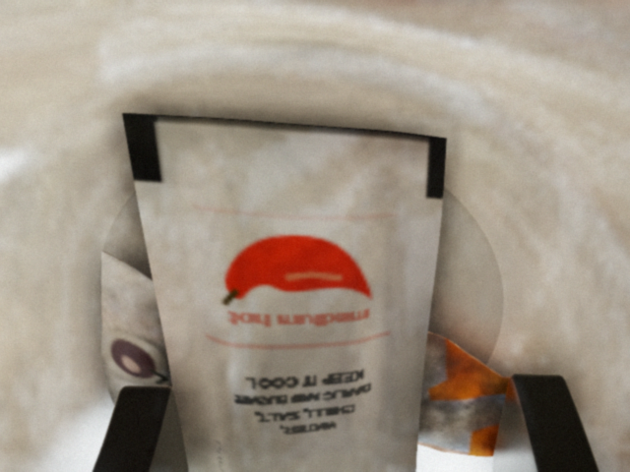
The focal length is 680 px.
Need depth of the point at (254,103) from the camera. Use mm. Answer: 88 mm
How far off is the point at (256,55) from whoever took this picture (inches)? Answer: 3.1 in
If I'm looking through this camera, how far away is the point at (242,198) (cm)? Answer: 8.4 cm
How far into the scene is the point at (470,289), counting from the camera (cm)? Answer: 10.4 cm
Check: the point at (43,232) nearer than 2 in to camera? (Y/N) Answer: N
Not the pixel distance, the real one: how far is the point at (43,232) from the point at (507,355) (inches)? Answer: 2.9 in
